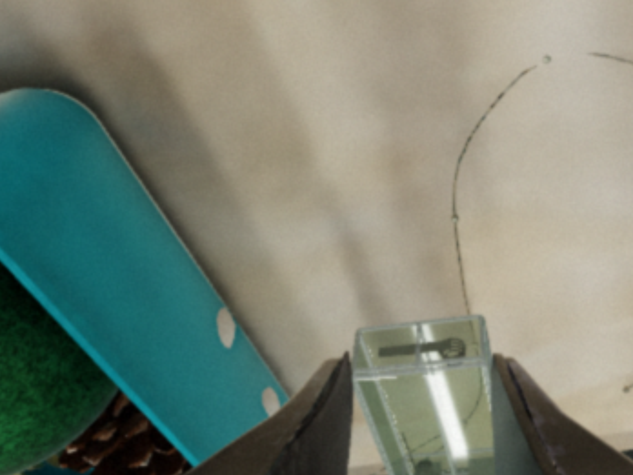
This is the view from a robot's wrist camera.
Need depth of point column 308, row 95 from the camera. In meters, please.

approx. 0.162 meters

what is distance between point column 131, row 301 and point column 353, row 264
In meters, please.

approx. 0.066 meters

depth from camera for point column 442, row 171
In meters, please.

approx. 0.171 meters

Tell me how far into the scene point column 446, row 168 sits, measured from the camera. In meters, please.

approx. 0.170 meters

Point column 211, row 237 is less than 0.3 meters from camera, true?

yes

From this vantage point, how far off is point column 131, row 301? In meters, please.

approx. 0.162 meters

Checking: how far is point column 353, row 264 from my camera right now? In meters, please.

approx. 0.197 meters

